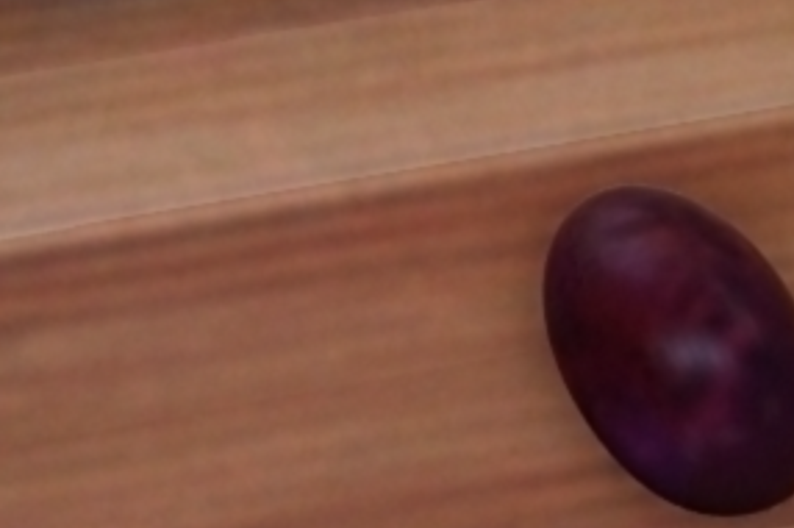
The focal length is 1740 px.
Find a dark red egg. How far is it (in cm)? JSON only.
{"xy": [687, 421], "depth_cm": 21.0}
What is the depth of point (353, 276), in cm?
23.4
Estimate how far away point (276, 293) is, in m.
0.232
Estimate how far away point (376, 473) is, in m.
0.218
